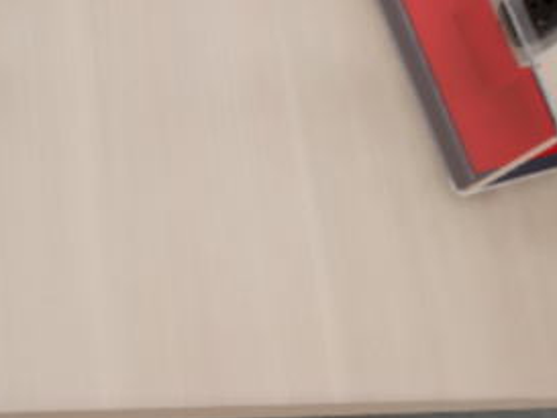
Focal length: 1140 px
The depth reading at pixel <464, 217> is 484 mm.
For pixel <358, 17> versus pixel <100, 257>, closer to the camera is pixel <100, 257>.
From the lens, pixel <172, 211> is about 396 mm away.
